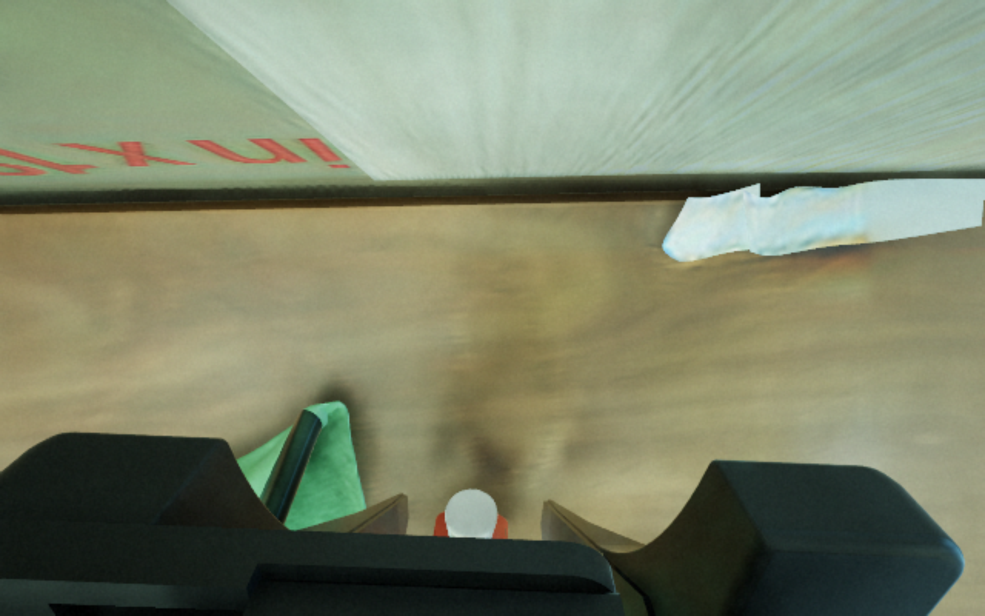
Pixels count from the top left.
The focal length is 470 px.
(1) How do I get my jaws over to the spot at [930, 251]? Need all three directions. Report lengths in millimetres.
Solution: 149 mm right, 74 mm up, 41 mm forward
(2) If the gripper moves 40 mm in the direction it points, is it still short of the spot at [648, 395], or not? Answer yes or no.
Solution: No
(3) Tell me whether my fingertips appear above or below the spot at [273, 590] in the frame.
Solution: Above
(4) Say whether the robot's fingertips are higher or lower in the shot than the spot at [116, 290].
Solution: Lower
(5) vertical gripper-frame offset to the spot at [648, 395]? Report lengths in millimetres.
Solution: 26 mm up
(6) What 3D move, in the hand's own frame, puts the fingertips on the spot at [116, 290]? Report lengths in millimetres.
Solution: 122 mm left, 61 mm up, 36 mm forward
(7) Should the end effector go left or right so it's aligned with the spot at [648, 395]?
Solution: Right
